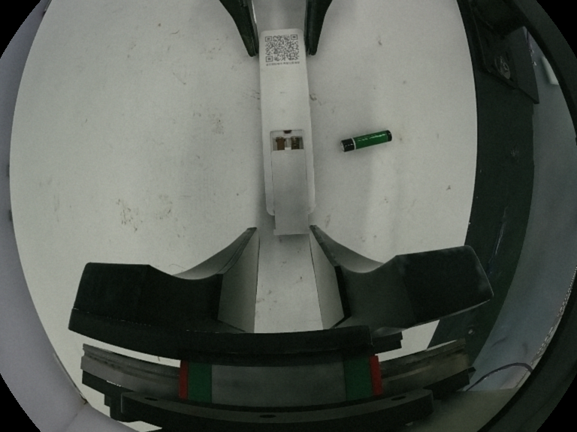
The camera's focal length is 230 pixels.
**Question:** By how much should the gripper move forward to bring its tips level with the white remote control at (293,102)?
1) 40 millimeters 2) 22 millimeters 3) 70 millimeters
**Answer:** 3

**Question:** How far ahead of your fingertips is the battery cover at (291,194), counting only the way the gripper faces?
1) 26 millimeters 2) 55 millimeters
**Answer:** 1

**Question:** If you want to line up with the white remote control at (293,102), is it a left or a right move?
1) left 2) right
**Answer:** 2

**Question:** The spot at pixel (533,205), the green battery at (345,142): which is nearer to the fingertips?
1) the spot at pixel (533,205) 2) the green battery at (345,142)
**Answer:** 2

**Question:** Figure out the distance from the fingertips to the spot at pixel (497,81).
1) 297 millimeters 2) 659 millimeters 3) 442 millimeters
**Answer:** 1

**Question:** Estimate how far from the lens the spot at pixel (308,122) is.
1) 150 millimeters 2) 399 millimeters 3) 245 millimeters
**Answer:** 1

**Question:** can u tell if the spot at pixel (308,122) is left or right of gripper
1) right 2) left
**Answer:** 1

